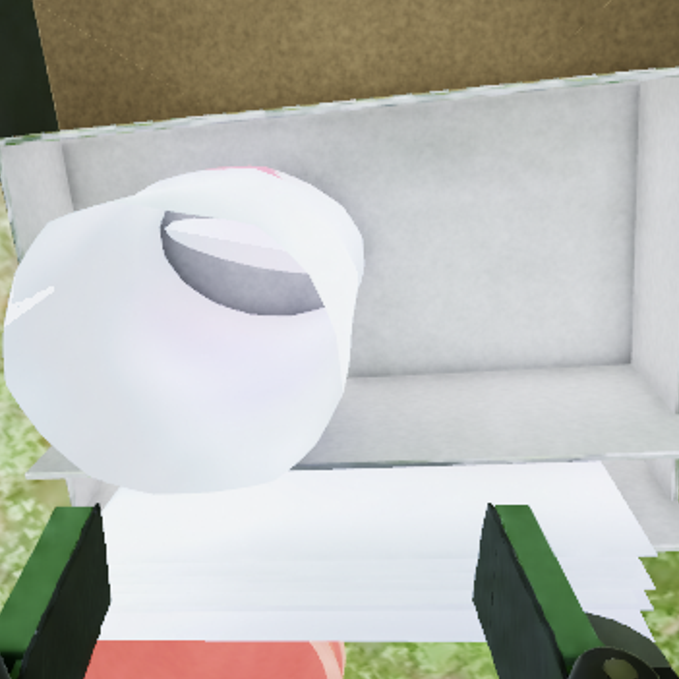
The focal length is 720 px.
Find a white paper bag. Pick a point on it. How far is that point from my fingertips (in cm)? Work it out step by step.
Where the fingertips would meet: pixel (292, 525), depth ≈ 15.5 cm
White paper bag: pixel (233, 422), depth ≈ 25.7 cm
Forward = object depth − fingertip depth = 25.7 − 15.5 = 10.2 cm
Right of the fingertips ≈ -2.3 cm
Down from the fingertips ≈ -0.6 cm
Distance = √(forward² + right² + down²) = √(10.2² + (-2.3)² + (-0.6)²) = 10.5 cm
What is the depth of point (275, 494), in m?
0.263
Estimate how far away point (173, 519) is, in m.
0.254
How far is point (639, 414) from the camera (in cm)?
28.7
